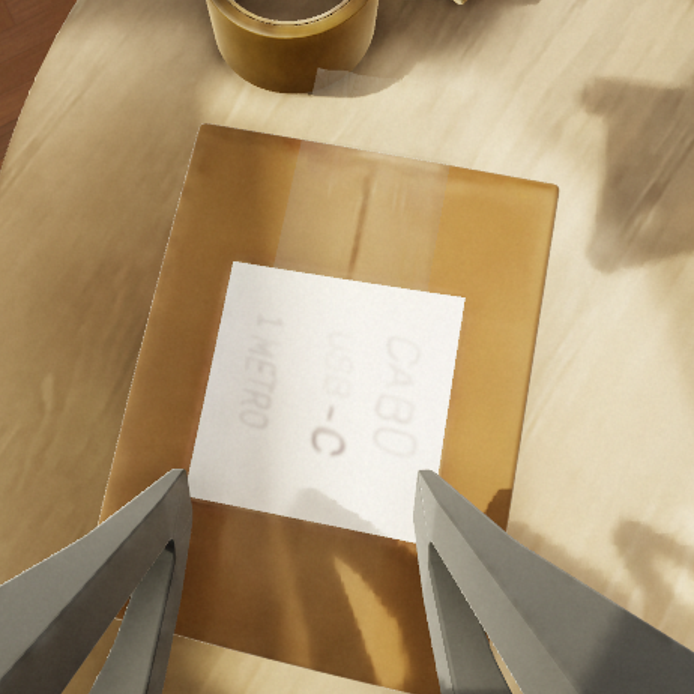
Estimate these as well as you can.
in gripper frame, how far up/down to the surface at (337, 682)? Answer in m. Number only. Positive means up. -0.180
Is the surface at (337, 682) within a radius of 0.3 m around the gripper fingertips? yes
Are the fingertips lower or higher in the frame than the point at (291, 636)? higher
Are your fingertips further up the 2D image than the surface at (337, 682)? yes
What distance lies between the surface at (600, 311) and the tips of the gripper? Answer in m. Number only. 0.233
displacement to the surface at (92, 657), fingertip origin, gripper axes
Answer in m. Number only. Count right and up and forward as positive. -0.103, -0.176, 0.071
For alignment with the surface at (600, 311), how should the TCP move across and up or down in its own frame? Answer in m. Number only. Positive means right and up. 0.153, -0.030
